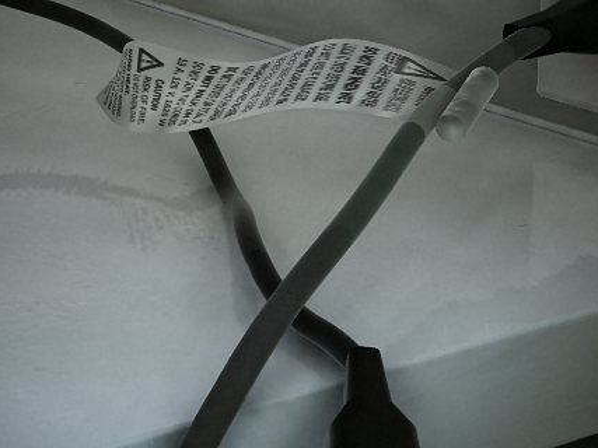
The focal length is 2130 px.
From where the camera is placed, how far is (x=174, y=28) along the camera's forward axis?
91.4cm

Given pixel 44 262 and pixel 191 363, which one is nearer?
pixel 191 363

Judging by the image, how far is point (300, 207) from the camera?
67.1 centimetres

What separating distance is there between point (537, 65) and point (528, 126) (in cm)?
2.2

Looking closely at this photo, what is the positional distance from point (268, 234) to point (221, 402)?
0.485 ft

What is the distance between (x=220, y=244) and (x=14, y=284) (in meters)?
0.068

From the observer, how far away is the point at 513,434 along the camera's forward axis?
1.893ft

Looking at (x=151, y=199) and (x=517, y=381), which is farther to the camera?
(x=151, y=199)

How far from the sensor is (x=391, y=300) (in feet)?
1.937

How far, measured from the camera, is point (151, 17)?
0.935 m

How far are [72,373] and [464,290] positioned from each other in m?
0.122

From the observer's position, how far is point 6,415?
51.1 centimetres

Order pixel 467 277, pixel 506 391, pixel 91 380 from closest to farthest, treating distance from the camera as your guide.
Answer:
1. pixel 91 380
2. pixel 506 391
3. pixel 467 277

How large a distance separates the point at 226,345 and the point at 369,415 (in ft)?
0.190

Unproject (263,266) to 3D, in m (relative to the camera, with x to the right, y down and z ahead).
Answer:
(-0.010, 0.012, 0.582)

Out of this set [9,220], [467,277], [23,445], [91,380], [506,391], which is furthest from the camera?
[9,220]

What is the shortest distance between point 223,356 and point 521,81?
0.259 m

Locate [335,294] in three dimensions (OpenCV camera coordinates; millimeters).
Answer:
(10, 20, 594)

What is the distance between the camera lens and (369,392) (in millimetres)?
520

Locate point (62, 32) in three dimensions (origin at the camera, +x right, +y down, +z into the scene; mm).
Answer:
(-100, -81, 904)

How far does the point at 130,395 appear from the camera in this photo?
0.523 m

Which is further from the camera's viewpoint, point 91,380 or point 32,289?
point 32,289

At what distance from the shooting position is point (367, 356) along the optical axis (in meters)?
0.529
